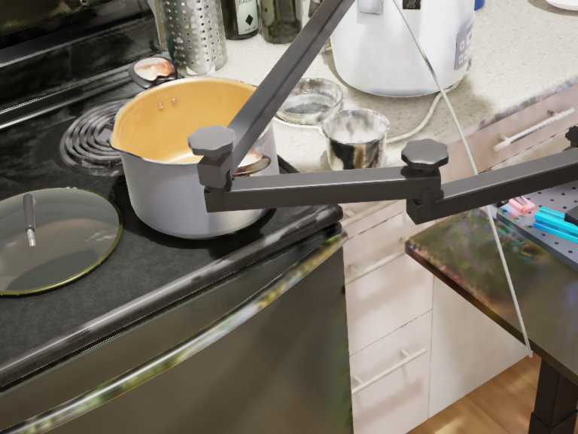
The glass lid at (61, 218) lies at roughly 4.0 feet from the camera.
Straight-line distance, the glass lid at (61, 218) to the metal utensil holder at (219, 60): 1.9 feet.
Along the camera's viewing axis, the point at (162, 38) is 5.8 feet out.
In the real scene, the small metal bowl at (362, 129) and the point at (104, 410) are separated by 2.0 feet, point to point.
